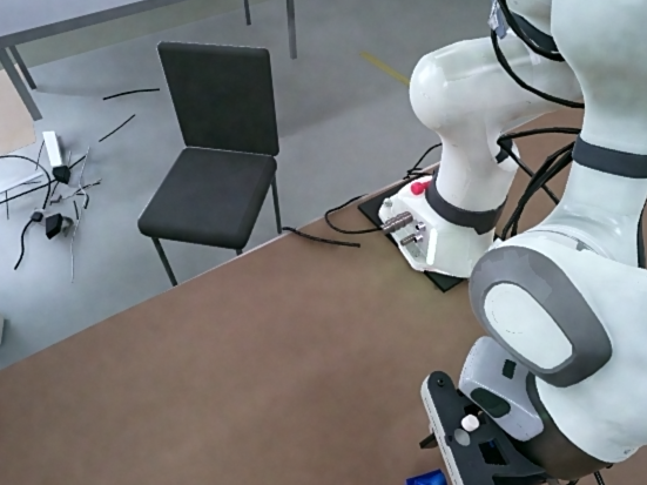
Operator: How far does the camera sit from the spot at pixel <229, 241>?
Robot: Approx. 128.8cm.
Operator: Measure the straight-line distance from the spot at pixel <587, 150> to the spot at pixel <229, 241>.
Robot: Approx. 103.1cm.
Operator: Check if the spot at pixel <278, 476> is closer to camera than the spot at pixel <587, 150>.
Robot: No.
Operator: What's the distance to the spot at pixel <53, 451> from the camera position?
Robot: Approx. 61.8cm.
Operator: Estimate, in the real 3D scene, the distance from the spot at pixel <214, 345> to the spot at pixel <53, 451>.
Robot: Approx. 25.6cm.
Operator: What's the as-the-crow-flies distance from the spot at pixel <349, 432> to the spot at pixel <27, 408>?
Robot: Approx. 47.5cm.
